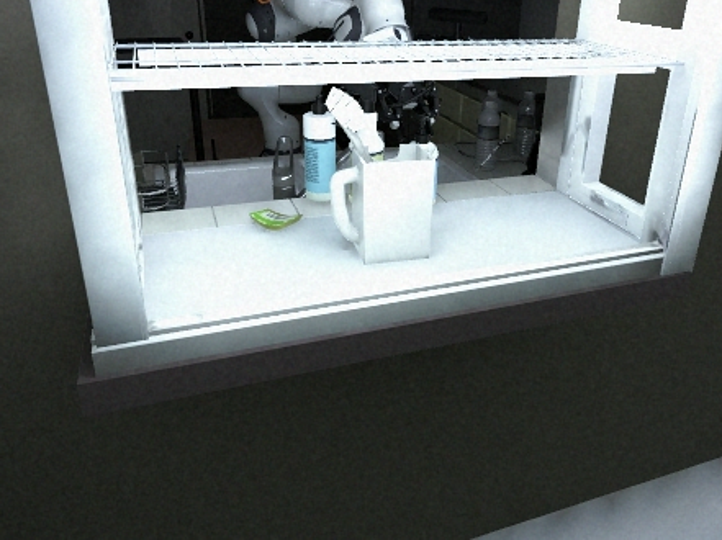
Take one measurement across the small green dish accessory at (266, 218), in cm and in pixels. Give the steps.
Physical span ≈ 7.9 cm
Edge pixels: (250, 216), (294, 223)
Span in the image = √((294 - 250)² + (223 - 216)²) = 45 px
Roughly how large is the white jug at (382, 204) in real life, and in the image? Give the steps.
Physical span ≈ 16.3 cm
Edge pixels: (330, 204), (431, 204)
Span in the image = 431 - 330 = 101 px
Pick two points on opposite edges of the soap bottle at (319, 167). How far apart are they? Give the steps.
Physical span ≈ 17.6 cm
Edge pixels: (319, 114), (319, 201)
Span in the image = 201 - 114 = 87 px
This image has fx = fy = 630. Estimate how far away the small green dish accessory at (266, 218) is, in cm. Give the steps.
Distance = focal length × physical span / span in the image = 630 × 7.9 / 45 = 110.6 cm
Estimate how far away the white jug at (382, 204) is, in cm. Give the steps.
Distance = focal length × physical span / span in the image = 630 × 16.3 / 101 = 101.7 cm
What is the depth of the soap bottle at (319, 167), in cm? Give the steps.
Distance = focal length × physical span / span in the image = 630 × 17.6 / 87 = 127.4 cm
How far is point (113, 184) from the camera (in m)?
0.699
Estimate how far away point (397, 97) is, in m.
1.229
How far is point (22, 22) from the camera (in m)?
0.905
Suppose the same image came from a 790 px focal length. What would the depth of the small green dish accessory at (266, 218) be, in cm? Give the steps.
Distance = focal length × physical span / span in the image = 790 × 7.9 / 45 = 138.7 cm
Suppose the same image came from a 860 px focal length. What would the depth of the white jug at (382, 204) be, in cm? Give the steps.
Distance = focal length × physical span / span in the image = 860 × 16.3 / 101 = 138.8 cm
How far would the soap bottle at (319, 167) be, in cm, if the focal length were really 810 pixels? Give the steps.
Distance = focal length × physical span / span in the image = 810 × 17.6 / 87 = 163.9 cm
